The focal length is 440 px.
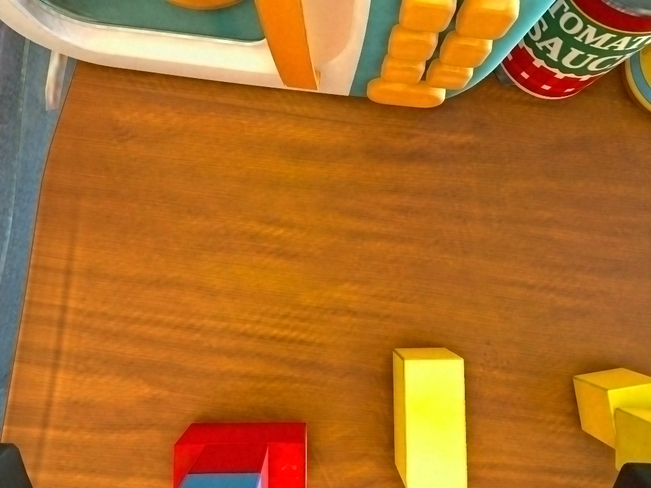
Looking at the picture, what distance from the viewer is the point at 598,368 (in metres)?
0.241

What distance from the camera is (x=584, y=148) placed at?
0.248 m

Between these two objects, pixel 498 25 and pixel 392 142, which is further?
pixel 392 142

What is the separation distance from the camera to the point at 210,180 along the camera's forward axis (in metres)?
0.241

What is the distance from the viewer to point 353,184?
0.798 ft

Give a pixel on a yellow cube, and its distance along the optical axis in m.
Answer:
(597, 408), 0.221 m

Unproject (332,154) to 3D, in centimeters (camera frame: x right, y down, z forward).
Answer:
(0.4, -4.9, 24.4)

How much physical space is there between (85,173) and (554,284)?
0.263 meters

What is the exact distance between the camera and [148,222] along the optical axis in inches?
9.40

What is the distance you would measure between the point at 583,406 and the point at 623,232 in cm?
9.8

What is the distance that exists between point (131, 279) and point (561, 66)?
0.244 m

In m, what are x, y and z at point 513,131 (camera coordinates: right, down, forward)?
(0.106, -0.063, 0.248)

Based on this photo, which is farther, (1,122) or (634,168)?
(1,122)

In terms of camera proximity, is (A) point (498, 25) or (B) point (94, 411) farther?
(B) point (94, 411)

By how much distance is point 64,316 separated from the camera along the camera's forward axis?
234mm

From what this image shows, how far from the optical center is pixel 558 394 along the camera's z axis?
0.786 feet

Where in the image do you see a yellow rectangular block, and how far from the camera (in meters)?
[423,429], 0.208 meters

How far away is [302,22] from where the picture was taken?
0.157m

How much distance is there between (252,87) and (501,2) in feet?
0.464
